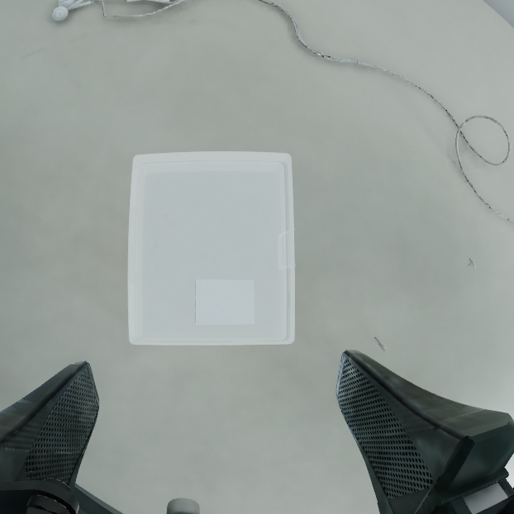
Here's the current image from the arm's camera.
- Could you work out how far sideways the hand must move to line up with the translucent case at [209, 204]?
- 0.1 cm left.
- Which way and how far, horizontally and vertically, to line the fingers up with the spot at [157, 450]?
- 4.3 cm left; 9.9 cm down.
- Give me the in-plane correction for aiming the gripper at the earphone cable at [473, 117].
- 18.7 cm right; 13.3 cm up.
- how far should the hand go to the side and up or down to be in front of the spot at [109, 195]
- 6.8 cm left; 6.3 cm up.
